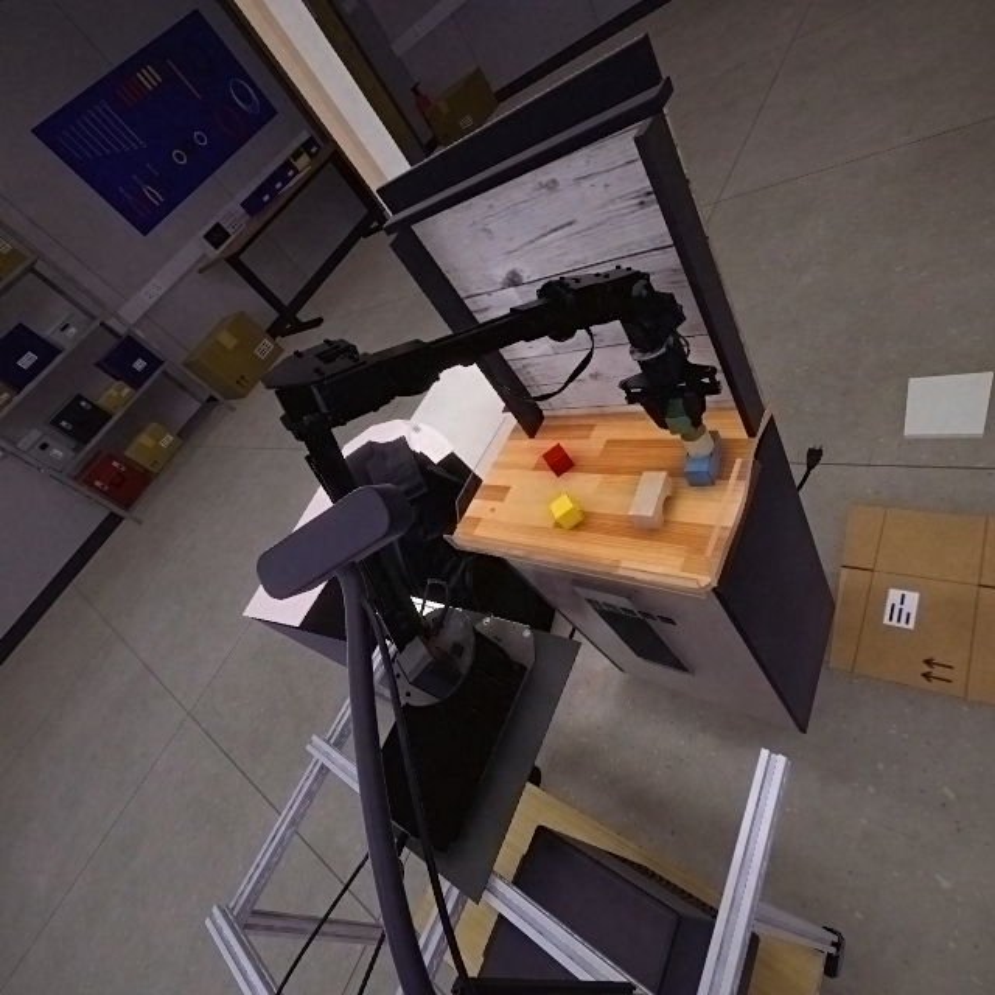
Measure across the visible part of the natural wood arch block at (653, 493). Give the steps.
Physical size ≈ 7.0 cm
Opposite edges: (642, 528), (660, 471)
Apparent size = √((660 - 642)² + (528 - 471)²) = 60 px
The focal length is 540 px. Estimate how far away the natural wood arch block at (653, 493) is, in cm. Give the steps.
Depth = focal length · physical size / apparent size = 540 · 7.0 / 60 = 63.0 cm
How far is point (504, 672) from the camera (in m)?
0.56
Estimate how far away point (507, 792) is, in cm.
51.7
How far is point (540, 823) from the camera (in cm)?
86.1
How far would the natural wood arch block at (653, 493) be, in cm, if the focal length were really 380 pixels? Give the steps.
Depth = focal length · physical size / apparent size = 380 · 7.0 / 60 = 44.3 cm
